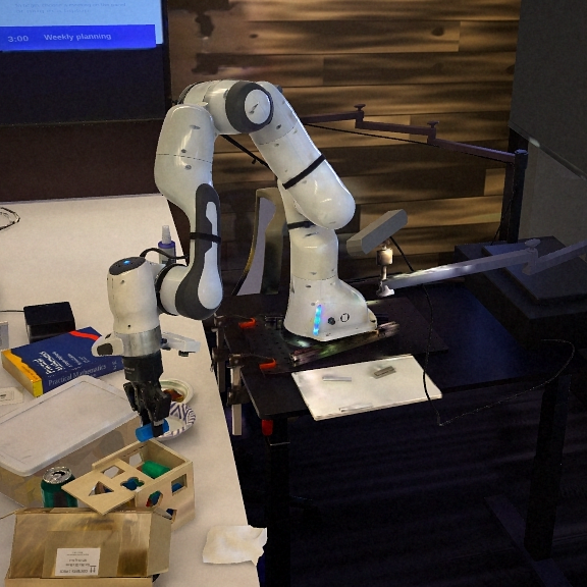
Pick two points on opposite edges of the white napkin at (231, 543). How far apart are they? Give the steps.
Actual size ≈ 11.6 cm
Edge pixels: (205, 542), (263, 545)
Size in pixels = sqrt((263 - 205)^2 + (545 - 542)^2) = 58 px
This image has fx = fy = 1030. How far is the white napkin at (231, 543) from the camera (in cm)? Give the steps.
Distance from the camera = focal length * actual size / size in pixels = 1030 * 11.6 / 58 = 206.0 cm
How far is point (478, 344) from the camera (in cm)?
257.3
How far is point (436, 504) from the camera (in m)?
3.440
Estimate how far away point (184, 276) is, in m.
1.980
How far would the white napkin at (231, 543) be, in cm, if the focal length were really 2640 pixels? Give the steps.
Distance from the camera = focal length * actual size / size in pixels = 2640 * 11.6 / 58 = 528.0 cm
